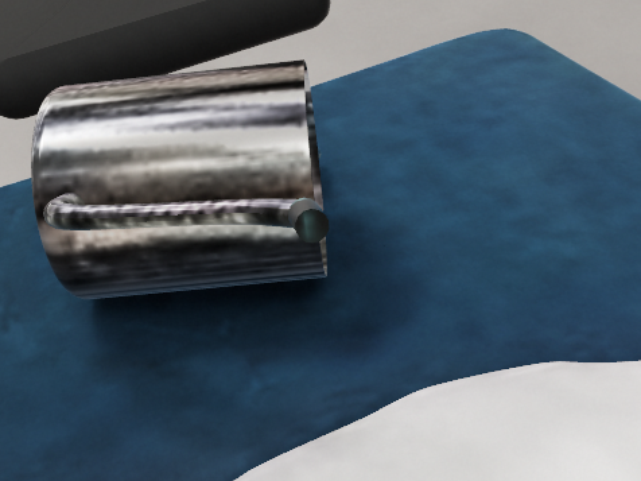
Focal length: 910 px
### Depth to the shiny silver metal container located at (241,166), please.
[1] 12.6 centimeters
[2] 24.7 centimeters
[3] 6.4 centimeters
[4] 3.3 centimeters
[2] 24.7 centimeters

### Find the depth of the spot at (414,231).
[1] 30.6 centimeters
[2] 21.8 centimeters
[1] 30.6 centimeters

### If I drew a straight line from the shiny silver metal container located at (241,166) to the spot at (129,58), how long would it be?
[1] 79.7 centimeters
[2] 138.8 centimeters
[1] 79.7 centimeters

